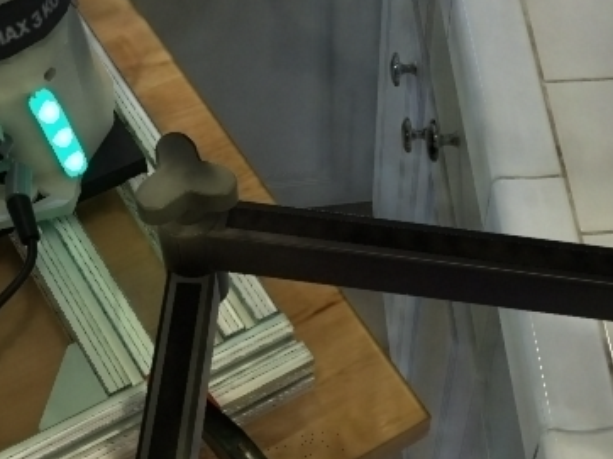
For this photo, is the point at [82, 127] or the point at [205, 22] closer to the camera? The point at [82, 127].
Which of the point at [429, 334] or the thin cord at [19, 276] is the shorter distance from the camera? The thin cord at [19, 276].
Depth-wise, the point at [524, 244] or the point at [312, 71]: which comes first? The point at [524, 244].
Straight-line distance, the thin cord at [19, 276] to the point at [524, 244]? ~34.1 cm.
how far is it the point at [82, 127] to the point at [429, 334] ~45.7 cm.
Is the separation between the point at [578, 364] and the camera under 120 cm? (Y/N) Y.
